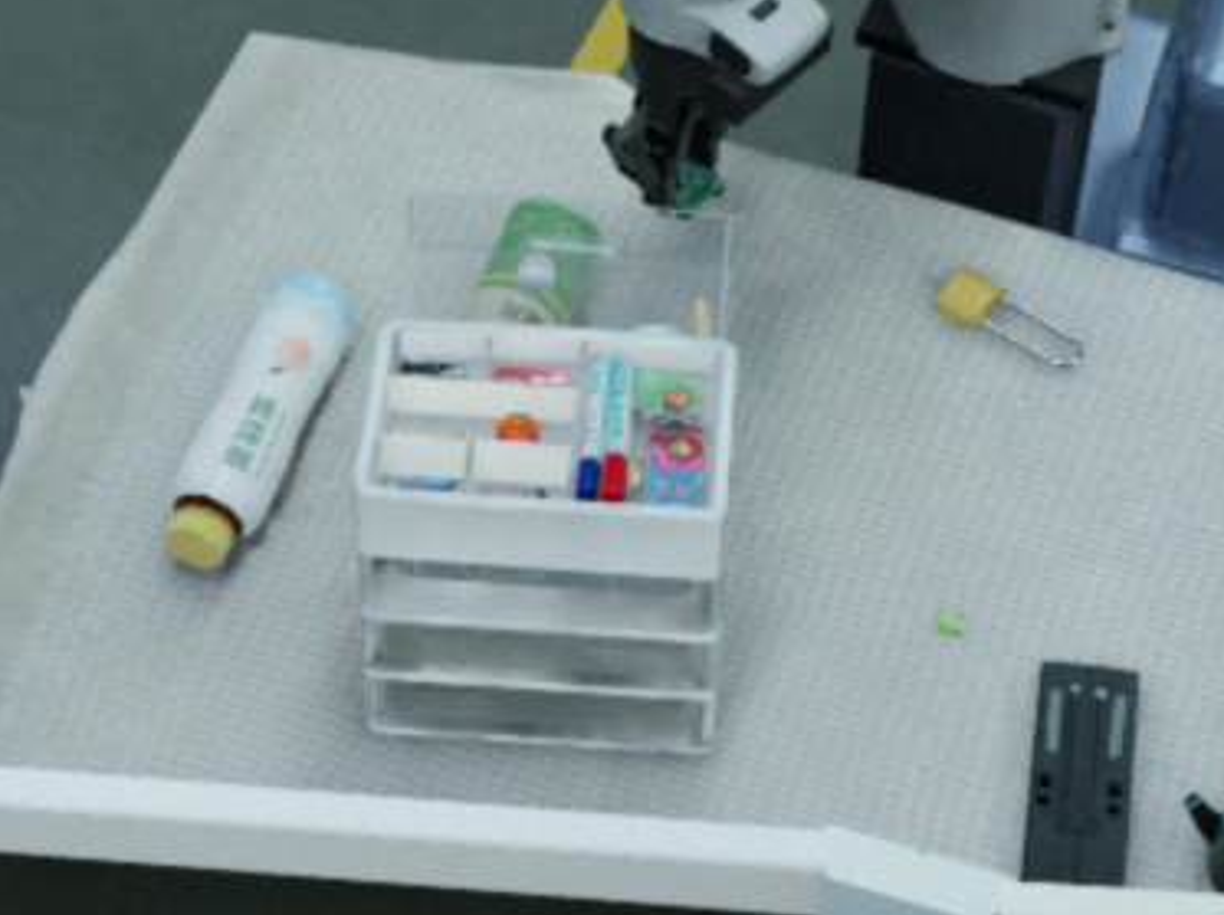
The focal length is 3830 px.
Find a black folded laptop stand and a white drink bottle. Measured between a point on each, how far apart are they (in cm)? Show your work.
Black folded laptop stand: pixel (1068, 726), depth ~ 235.5 cm
White drink bottle: pixel (234, 464), depth ~ 242.3 cm
Offset across the image ~ 54.1 cm
Depth offset = 242.3 - 235.5 = 6.8 cm
Straight-line distance = sqrt(offset across the image**2 + depth offset**2) = sqrt(54.1**2 + 6.8**2) = 54.5 cm
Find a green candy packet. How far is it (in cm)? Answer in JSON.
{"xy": [664, 405], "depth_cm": 226.1}
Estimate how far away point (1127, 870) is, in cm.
231.0
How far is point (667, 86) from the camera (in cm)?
237.5
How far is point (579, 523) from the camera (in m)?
2.182
